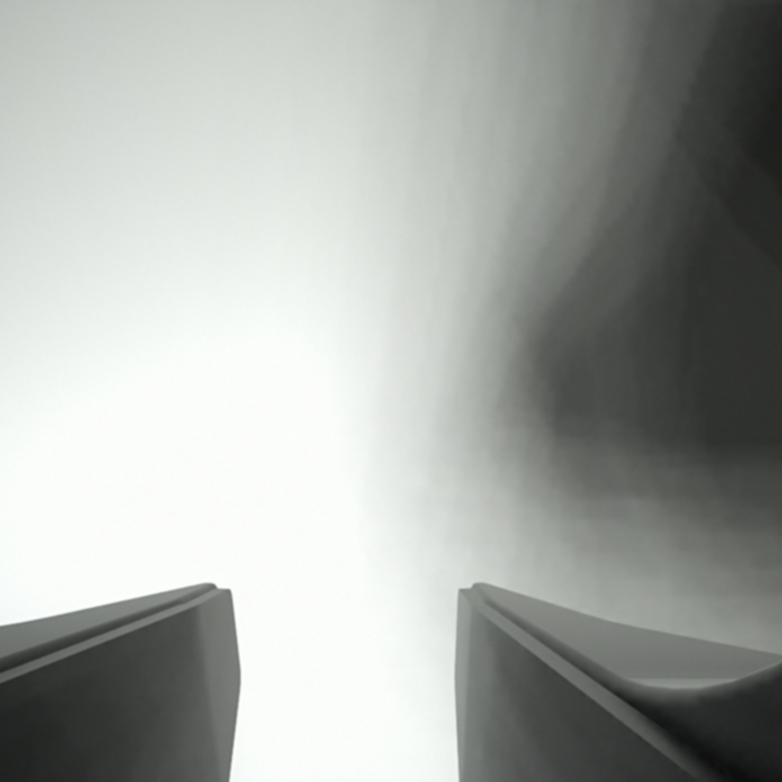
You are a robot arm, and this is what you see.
Question: Is the surface at 619,67 within a radius of 22 cm around the gripper fingertips? True or false?
Answer: true

Question: What's the left-right separation from the fingertips to the surface at 445,52, in centimeters?
Answer: 1.1 cm to the right

Question: does the gripper's pointing line pass within 2 cm of the surface at 349,406
True or false?
Answer: false

Question: find the forward offset of the surface at 445,52 from the fingertips along the tool axis
Use centimeters.
Answer: approximately 9.9 cm

Question: Determine if the end effector, advanced 10 cm along its pointing direction, would still be short of the surface at 349,406. True or false?
Answer: false

